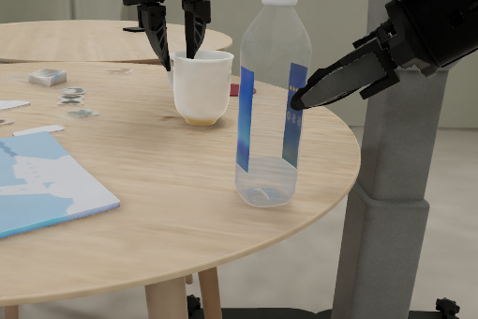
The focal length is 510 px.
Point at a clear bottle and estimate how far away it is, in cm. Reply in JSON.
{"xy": [277, 135], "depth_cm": 49.2}
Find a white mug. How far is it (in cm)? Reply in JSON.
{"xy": [201, 77], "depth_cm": 73.6}
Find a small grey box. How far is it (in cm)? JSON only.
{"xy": [48, 75], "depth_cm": 101.4}
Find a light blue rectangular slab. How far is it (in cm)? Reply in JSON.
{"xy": [7, 187], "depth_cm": 54.9}
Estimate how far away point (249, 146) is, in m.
0.50
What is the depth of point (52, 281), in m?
0.40
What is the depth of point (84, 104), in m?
0.89
